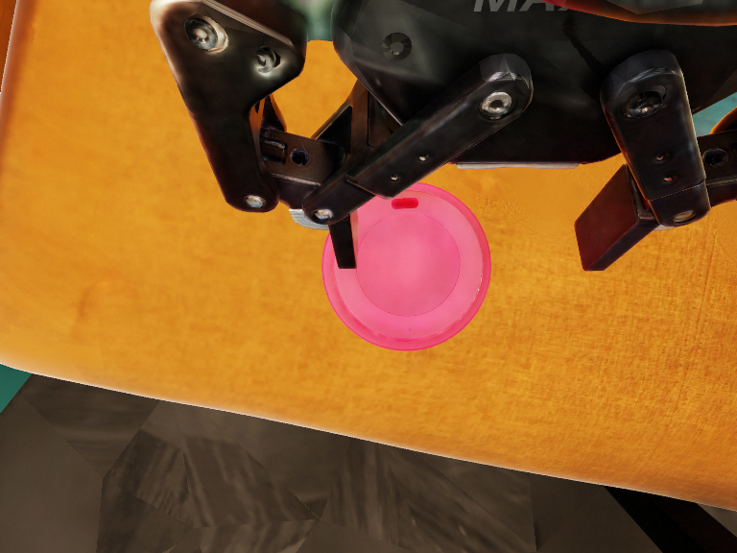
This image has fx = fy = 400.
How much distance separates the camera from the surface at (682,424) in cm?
39.6
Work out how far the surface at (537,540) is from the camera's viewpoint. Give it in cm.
86.6
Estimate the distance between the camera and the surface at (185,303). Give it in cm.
40.0
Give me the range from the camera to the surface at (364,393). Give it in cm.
41.3
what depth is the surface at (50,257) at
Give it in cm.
39.4
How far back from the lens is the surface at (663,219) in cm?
11.1
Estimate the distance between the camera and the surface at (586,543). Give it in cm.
86.2
